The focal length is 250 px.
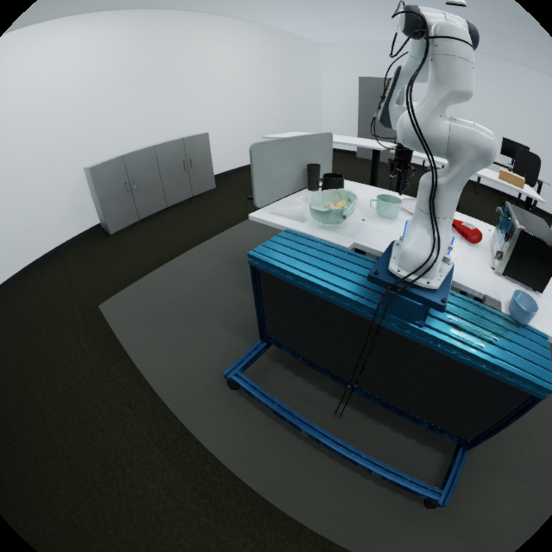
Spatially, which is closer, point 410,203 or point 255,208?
point 410,203

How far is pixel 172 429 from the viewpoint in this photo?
877 mm

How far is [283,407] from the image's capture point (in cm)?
87.0

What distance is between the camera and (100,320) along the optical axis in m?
1.405

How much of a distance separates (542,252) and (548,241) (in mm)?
47

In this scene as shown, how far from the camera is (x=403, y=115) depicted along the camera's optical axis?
1.463 feet

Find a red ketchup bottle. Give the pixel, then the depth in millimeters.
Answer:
(463,227), 884 millimeters

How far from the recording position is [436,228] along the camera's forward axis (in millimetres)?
504

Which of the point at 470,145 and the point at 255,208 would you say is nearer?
the point at 470,145

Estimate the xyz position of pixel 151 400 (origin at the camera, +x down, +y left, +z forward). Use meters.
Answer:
(0.587, 0.587, 0.985)

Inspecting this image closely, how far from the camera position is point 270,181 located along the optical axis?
1169 mm

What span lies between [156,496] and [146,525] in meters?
0.145

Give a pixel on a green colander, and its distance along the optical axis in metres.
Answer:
[314,209], 0.911 metres

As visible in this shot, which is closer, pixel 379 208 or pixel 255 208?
pixel 379 208

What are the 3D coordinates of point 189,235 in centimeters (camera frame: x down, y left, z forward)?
(-38.1, 82.3, 227.2)

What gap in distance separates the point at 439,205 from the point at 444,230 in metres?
0.066

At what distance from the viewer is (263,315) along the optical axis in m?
1.010

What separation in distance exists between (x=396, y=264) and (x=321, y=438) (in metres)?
0.648

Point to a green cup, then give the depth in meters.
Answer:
(388, 205), 1.011 meters

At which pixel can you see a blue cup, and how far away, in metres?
(525, 305), 0.535 metres

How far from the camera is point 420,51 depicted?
1.370ft
